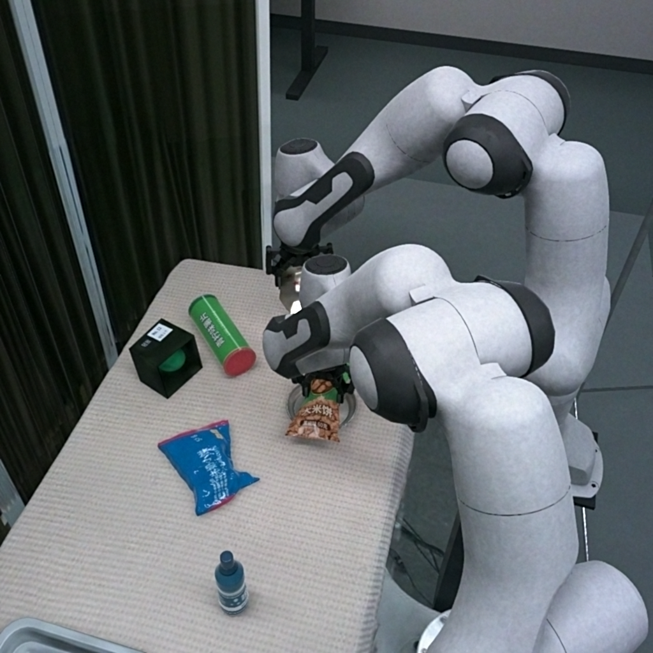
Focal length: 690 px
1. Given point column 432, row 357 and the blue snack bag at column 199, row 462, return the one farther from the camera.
the blue snack bag at column 199, row 462
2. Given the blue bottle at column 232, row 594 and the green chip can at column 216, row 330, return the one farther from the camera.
the green chip can
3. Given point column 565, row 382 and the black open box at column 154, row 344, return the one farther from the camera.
the black open box at column 154, row 344
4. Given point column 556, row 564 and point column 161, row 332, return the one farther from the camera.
point column 161, row 332
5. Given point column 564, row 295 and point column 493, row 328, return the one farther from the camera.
point column 564, row 295
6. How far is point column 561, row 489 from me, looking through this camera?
roughly 63.4 centimeters
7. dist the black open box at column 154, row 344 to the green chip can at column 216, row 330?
roughly 13.2 centimeters
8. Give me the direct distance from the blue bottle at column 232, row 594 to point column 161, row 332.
roughly 56.3 centimeters
